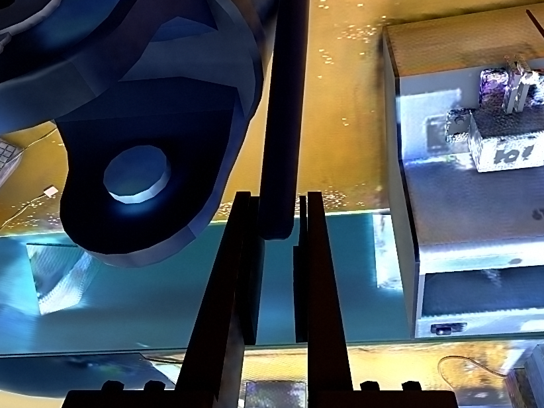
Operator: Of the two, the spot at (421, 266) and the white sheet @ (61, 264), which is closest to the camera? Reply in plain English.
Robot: Between the spot at (421, 266) and the white sheet @ (61, 264), the lens is nearest to the spot at (421, 266).
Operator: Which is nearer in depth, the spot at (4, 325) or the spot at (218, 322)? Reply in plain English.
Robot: Of the spot at (4, 325) and the spot at (218, 322), the shallower in depth is the spot at (218, 322).
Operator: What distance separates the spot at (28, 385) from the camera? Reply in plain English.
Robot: Measured from the camera, the spot at (28, 385) is 86.1 centimeters away.
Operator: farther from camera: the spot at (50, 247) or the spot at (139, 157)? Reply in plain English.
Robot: Comparing the spot at (50, 247) with the spot at (139, 157), the object at greater depth is the spot at (50, 247).
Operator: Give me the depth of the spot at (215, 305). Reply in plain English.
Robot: The range from the camera to the spot at (215, 305) is 9.7 centimeters.
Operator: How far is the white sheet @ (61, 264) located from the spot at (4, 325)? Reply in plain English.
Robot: As the crow flies, the white sheet @ (61, 264) to the spot at (4, 325) is 28.9 centimeters.
